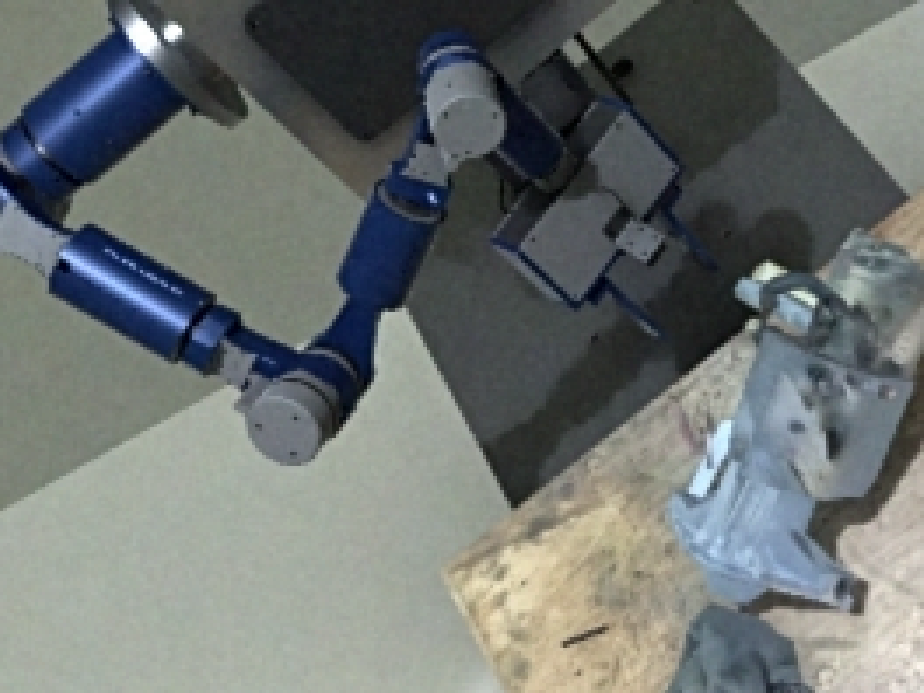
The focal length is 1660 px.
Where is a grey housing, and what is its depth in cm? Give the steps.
Position in the image: (792, 390)
Opposite edges: (744, 601), (867, 234)
Size in pixels = √((867 - 744)² + (601 - 234)²) = 387 px
Physical size ≈ 31.6 cm
Distance = focal length × physical size / size in pixels = 1660 × 31.6 / 387 = 135.5 cm
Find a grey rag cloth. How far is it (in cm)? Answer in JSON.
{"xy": [726, 680], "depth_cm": 134.6}
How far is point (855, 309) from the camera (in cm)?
132.5
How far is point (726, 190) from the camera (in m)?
1.77
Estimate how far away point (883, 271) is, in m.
1.31
